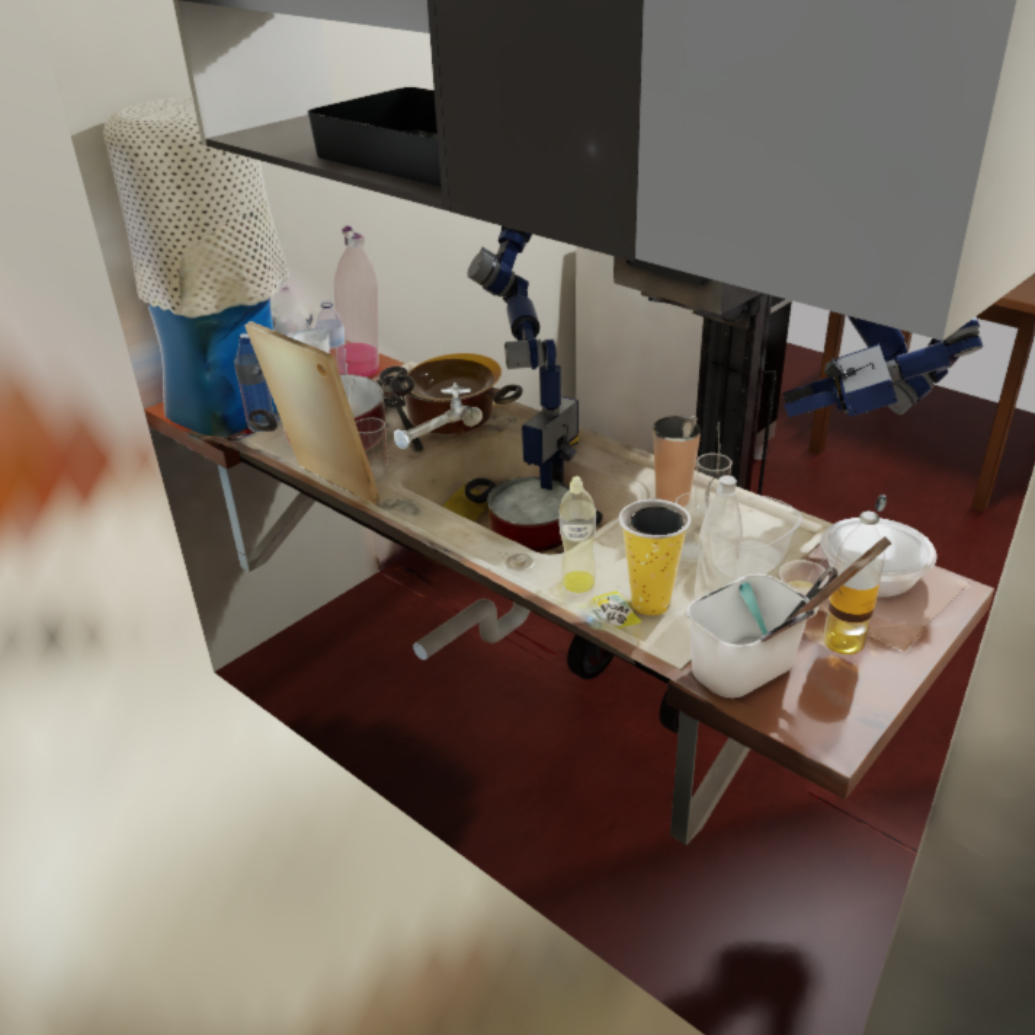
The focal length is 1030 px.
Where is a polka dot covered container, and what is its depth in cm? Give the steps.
Position in the image: (172, 208)
Edges: (173, 97), (219, 312)
Size in the image = sqrt((219 - 173)**2 + (312 - 97)**2) = 220 px
True size ~ 43.4 cm
Distance from the camera = focal length * true size / size in the image = 1030 * 43.4 / 220 = 203.2 cm
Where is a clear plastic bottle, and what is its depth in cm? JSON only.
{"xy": [577, 516], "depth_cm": 171.0}
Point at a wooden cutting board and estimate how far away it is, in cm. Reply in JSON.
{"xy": [311, 429], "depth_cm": 205.9}
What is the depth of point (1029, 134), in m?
1.014
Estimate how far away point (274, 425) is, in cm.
219.1
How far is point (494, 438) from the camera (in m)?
2.329
